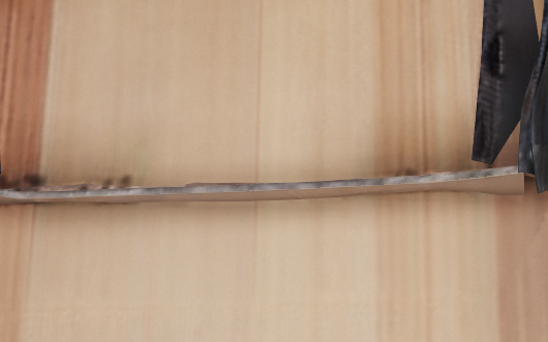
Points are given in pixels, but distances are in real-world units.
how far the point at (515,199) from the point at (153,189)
8.8 cm
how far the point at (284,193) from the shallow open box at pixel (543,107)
6.5 cm
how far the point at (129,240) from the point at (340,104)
6.4 cm
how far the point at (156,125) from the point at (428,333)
9.0 cm
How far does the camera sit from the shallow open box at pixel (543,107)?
26.4 cm
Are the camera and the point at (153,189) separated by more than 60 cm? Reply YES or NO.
NO
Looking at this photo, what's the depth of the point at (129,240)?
29.0 cm
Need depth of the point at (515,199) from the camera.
27.4 cm
